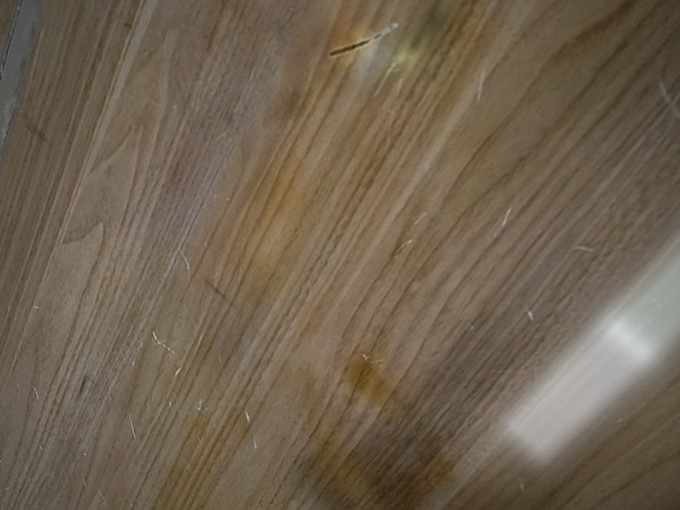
Estimate how far from the lens the spot at pixel (349, 498) is.
[A] 84 cm
[B] 45 cm
[C] 24 cm
[D] 158 cm
Answer:
B
Along the viewing direction, how far away is the spot at pixel (261, 498)?
[A] 79 cm
[B] 48 cm
[C] 29 cm
[D] 18 cm
Answer:
B
Depth of the spot at pixel (140, 326) from the viewer?
[A] 49 cm
[B] 88 cm
Answer:
A
Guess how far the spot at pixel (653, 283) is from the lens.
[A] 16 cm
[B] 4 cm
[C] 8 cm
[D] 34 cm
Answer:
D
At what distance from the camera does the spot at pixel (604, 182) appear?
[A] 34 cm
[B] 20 cm
[C] 58 cm
[D] 98 cm
Answer:
A
If I'm looking through this camera, how far away is the spot at pixel (217, 171)?
[A] 44 cm
[B] 80 cm
Answer:
A
